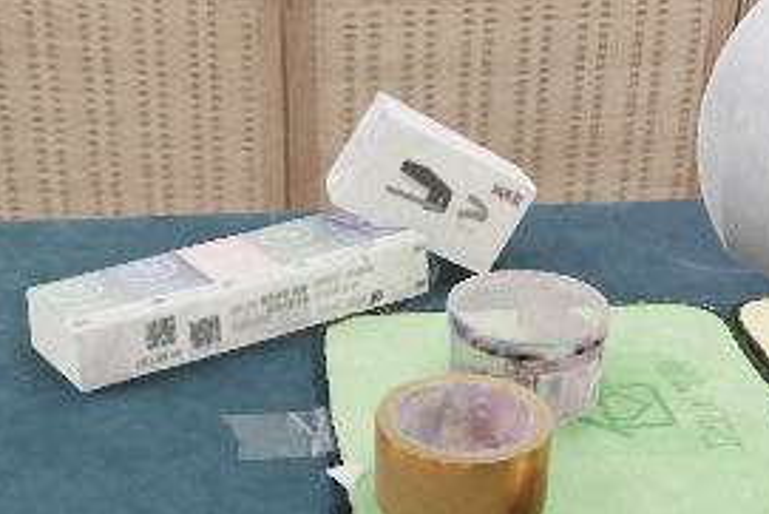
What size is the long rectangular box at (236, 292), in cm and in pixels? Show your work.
Physical size ≈ 28.3 cm
Opposite edges: (34, 346), (425, 243)
Apparent size = √((425 − 34)² + (346 − 243)²) = 404 px
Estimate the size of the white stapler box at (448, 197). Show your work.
Physical size ≈ 13.7 cm
Opposite edges: (346, 142), (511, 232)
Apparent size = √((511 − 346)² + (232 − 142)²) = 188 px
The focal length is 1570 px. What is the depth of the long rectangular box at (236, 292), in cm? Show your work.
Depth = focal length × physical size / apparent size = 1570 × 28.3 / 404 = 110.0 cm
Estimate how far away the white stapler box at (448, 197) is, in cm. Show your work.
Depth = focal length × physical size / apparent size = 1570 × 13.7 / 188 = 114.4 cm
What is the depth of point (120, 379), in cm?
101.6
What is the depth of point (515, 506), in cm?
86.9
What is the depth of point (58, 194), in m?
1.676
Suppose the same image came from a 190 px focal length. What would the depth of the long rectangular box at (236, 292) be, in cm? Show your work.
Depth = focal length × physical size / apparent size = 190 × 28.3 / 404 = 13.3 cm
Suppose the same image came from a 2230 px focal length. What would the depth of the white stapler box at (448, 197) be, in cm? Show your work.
Depth = focal length × physical size / apparent size = 2230 × 13.7 / 188 = 162.5 cm
